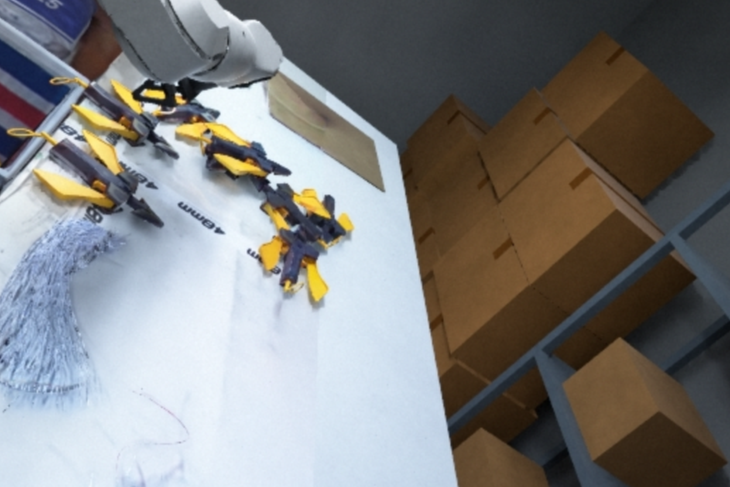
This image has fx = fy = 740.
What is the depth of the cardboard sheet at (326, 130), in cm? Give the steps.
Real size ≈ 44.0 cm
Edges: (268, 88), (381, 171)
Size in the image = √((381 − 268)² + (171 − 88)²) = 140 px
Depth = focal length × real size / size in the image = 740 × 44.0 / 140 = 232.6 cm
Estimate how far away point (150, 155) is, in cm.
144.6
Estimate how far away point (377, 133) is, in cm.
264.5
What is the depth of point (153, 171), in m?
1.41
